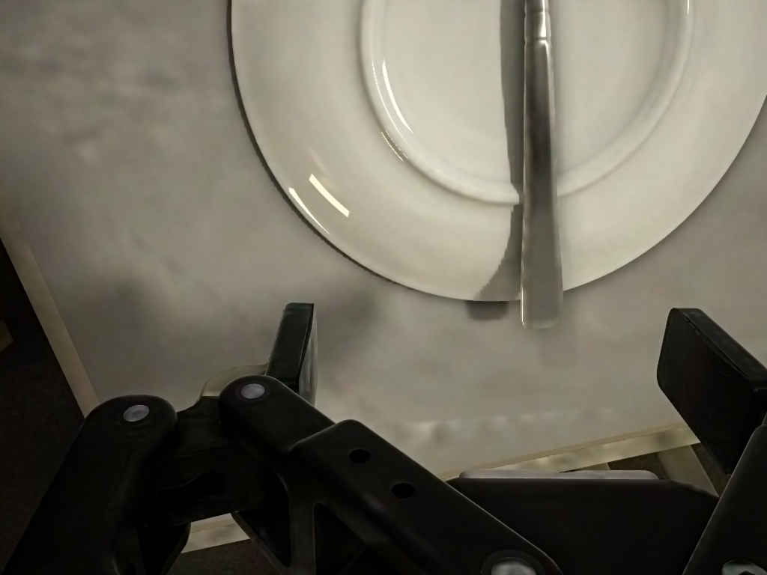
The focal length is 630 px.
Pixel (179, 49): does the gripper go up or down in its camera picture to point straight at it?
up

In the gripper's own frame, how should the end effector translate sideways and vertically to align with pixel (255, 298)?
left 3.1 inches / down 1.2 inches

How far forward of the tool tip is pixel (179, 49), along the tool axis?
3.5 inches

